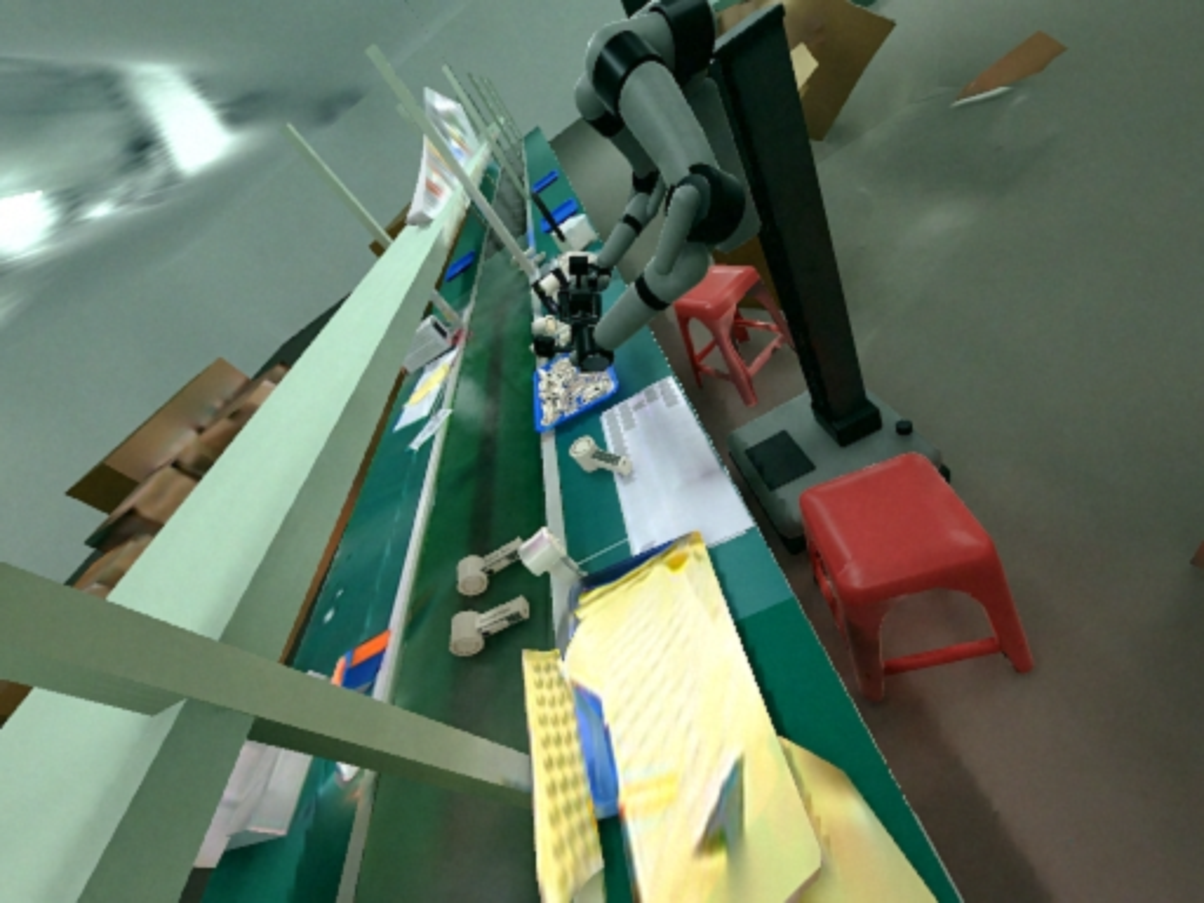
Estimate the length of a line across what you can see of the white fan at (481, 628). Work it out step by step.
Actual span ≈ 14.3 cm
Opposite edges: (451, 637), (528, 616)
Span in the image = √((528 - 451)² + (637 - 616)²) = 80 px
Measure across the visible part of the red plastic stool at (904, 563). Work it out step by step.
Actual span ≈ 45.3 cm
Opposite edges: (869, 465), (941, 665)
Span in the image = √((941 - 869)² + (665 - 465)²) = 213 px
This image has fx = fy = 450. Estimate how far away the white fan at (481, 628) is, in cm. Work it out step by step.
Distance = focal length × actual span / span in the image = 450 × 14.3 / 80 = 80.4 cm
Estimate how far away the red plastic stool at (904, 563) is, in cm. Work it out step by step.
Distance = focal length × actual span / span in the image = 450 × 45.3 / 213 = 95.7 cm
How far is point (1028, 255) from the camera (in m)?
1.688
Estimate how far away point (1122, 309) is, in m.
1.379
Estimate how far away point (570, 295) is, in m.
1.057
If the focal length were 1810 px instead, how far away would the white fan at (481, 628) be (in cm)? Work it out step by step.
Distance = focal length × actual span / span in the image = 1810 × 14.3 / 80 = 323.5 cm
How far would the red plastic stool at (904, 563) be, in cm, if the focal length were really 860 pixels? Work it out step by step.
Distance = focal length × actual span / span in the image = 860 × 45.3 / 213 = 182.9 cm
